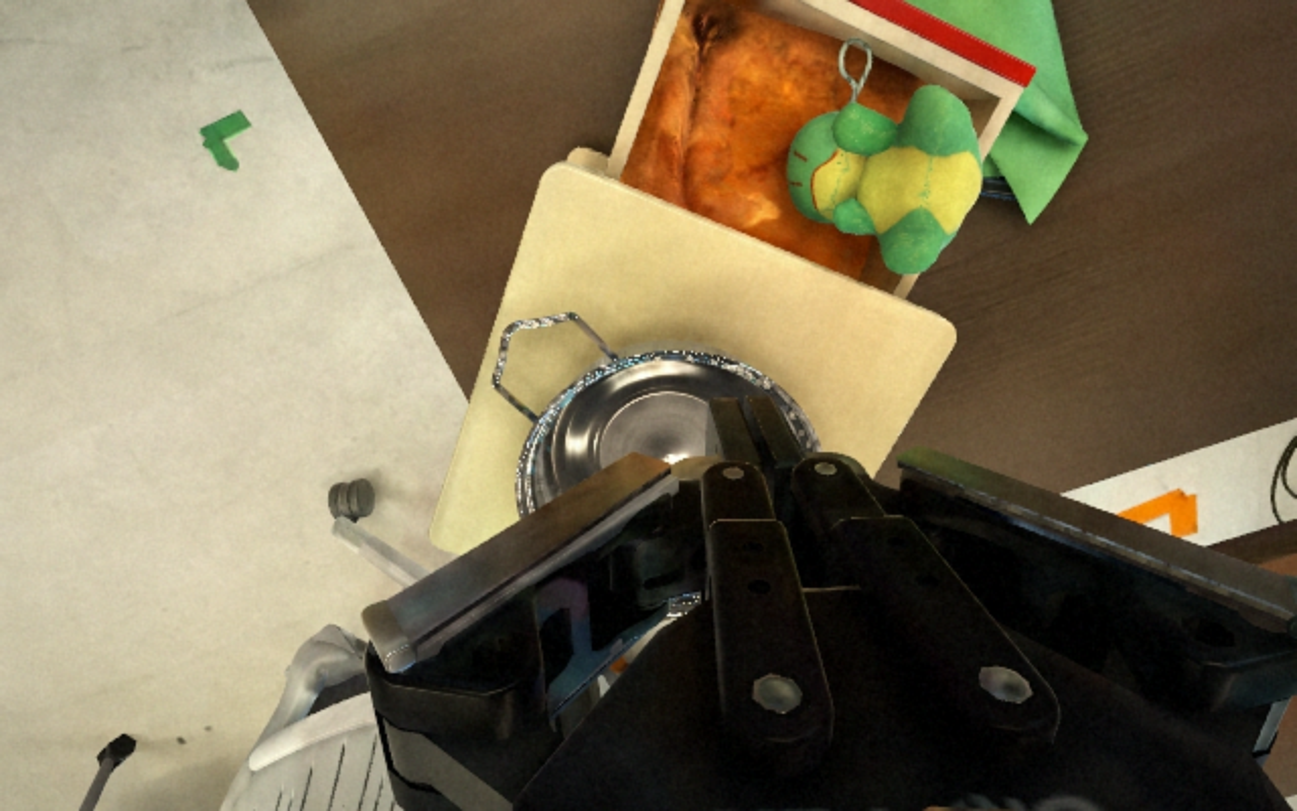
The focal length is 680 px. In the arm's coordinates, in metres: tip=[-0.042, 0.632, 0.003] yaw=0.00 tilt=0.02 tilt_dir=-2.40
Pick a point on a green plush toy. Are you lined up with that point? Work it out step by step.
Green plush toy: at (862, 153)
Spot straight below the gripper: (713, 352)
Offset right in the image ~ 0.045 m
Offset up in the image ~ 0.062 m
Image right, in the arm's axes = (cos(yaw), sin(yaw)) = (cos(0.00), sin(0.00)) = (1.000, 0.000)
Image up, in the arm's axes = (-sin(yaw), cos(yaw)) = (0.000, 1.000)
Move = offset right * image right + offset up * image up = 0.045 * (1.000, 0.000) + 0.062 * (0.000, 1.000) = (0.045, 0.062) m
New position = tip + move = (-0.042, 0.632) + (0.045, 0.062) = (0.003, 0.694) m
Length of the move = sqrt(0.045**2 + 0.062**2) = 0.077 m
Lined up (within 0.02 m)? 0.077 >= 0.02, so no
